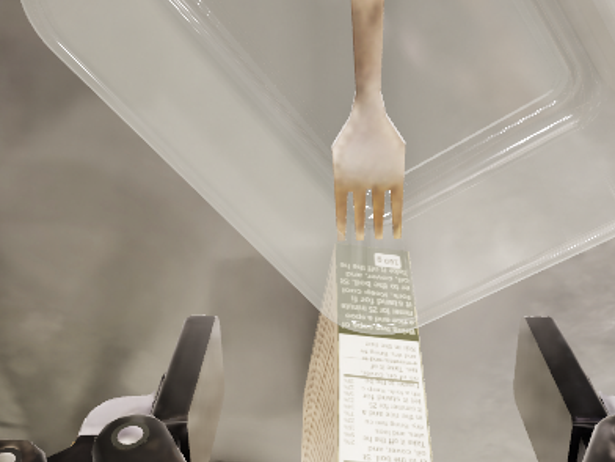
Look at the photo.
Query: Work out how far the spot at pixel (154, 412) is from the camera's viewpoint.
Result: ~130 mm
Query: Would you say the spot at pixel (449, 442) lies more than 250 mm from where the camera is? Yes or no?
Result: yes
Query: Find out if the spot at pixel (455, 387) is farther than 200 mm from the camera
Yes or no?
Result: yes
Query: How far does the camera sit from the spot at pixel (389, 459)?
Result: ~239 mm
Query: Determine whether the spot at pixel (399, 225) is positioned at a distance of less than 500 mm from the camera. Yes or no?
Result: yes
Query: What is the depth value of the spot at pixel (587, 371)?
Result: ~369 mm
Query: Say the depth of the spot at pixel (347, 357).
Result: ~270 mm
